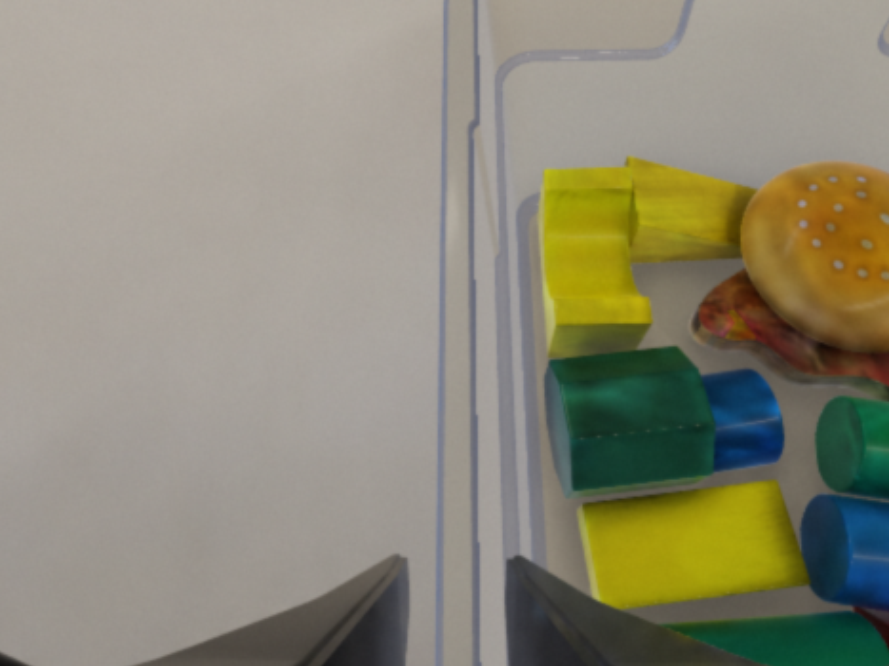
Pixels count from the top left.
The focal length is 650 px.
Relative to where the jaws point in the wrist view, the yellow ramp near (657, 206) is 0.6 inches up.
Looking down the gripper's axis, the fingertips are behind the toy hamburger near (870, 282) by 4.2 inches.
The gap between the jaw tips and pixel (86, 539) is about 6.1 inches.
Compared with the fingertips, the yellow ramp near (657, 206) sits off to the side by 2.7 inches to the right.
The lateral and vertical move bringing the gripper in line with the yellow arch near (579, 223) is 1.7 inches to the right and 0.4 inches up.
